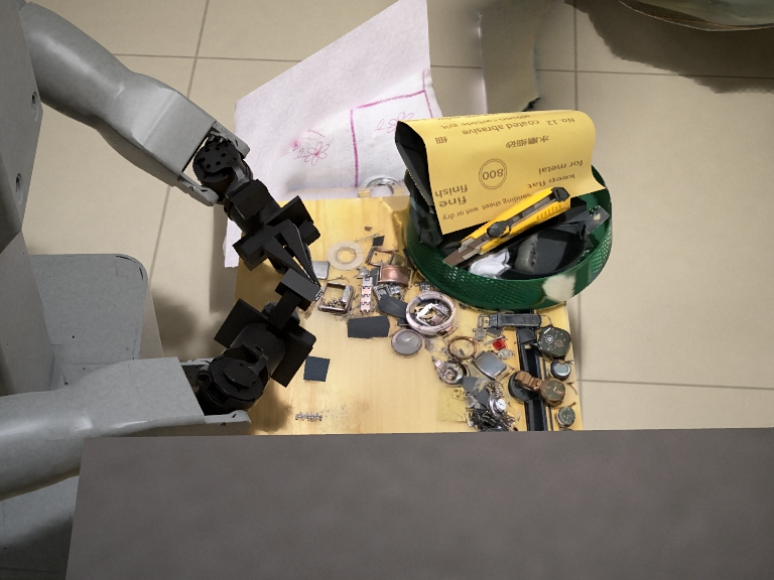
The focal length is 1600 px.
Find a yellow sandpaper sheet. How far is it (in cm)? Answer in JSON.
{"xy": [449, 176], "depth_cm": 206.1}
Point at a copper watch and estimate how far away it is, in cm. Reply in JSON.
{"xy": [549, 395], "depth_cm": 195.0}
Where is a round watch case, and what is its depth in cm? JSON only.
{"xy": [448, 328], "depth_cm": 202.1}
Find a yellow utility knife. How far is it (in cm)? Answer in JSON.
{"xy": [512, 221], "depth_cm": 204.4}
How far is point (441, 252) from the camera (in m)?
2.056
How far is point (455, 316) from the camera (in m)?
2.036
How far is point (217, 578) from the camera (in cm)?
124.3
